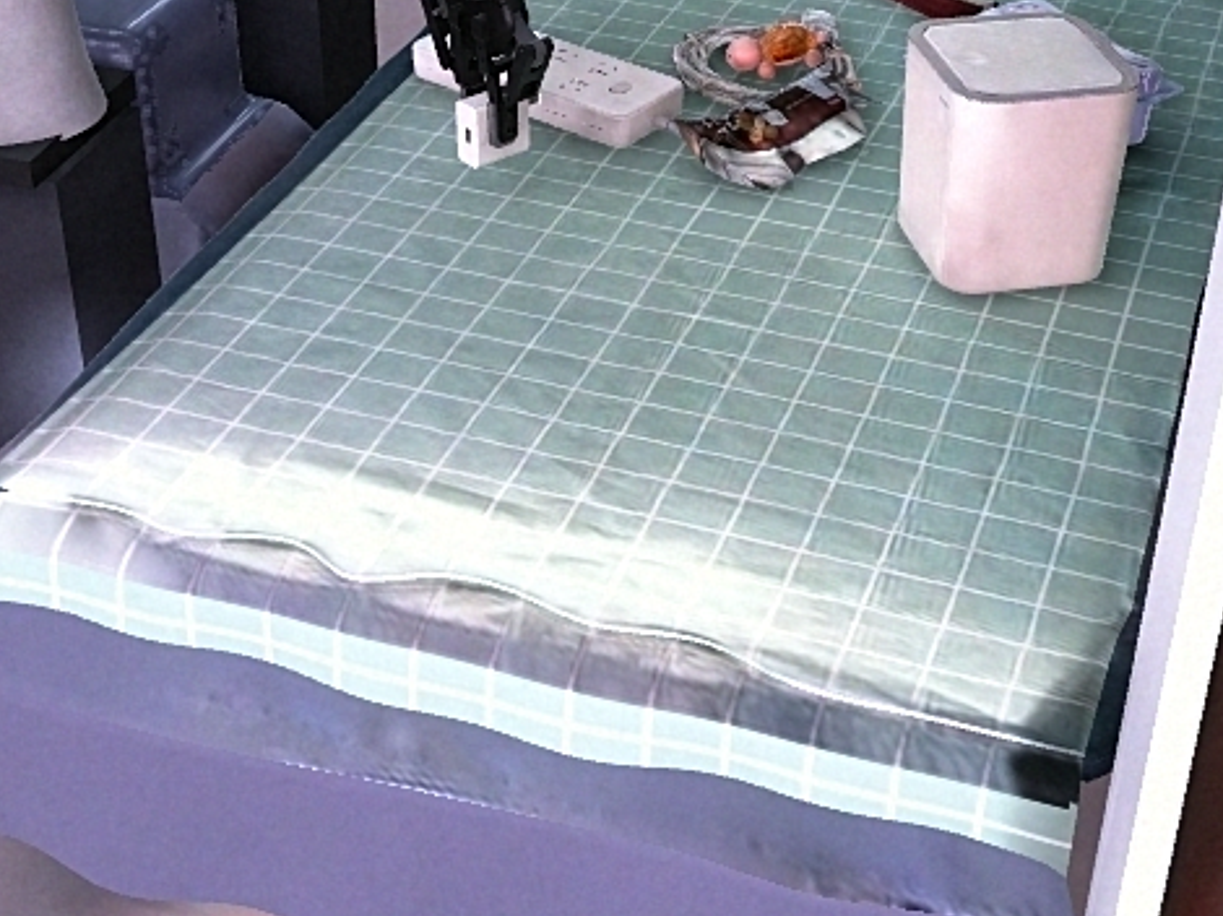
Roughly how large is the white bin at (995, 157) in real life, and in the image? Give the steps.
Physical span ~ 20.6 cm
Edge pixels: (1012, 290), (1026, 13)
Apparent span = sqrt((1026 - 1012)**2 + (290 - 13)**2) = 277 px
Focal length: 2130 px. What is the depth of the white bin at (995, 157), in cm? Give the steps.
Depth = focal length * physical span / apparent span = 2130 * 20.6 / 277 = 158.4 cm
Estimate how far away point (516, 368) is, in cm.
144.3
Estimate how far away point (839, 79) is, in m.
1.805
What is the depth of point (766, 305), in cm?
152.3
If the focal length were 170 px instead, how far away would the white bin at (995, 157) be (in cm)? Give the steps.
Depth = focal length * physical span / apparent span = 170 * 20.6 / 277 = 12.6 cm
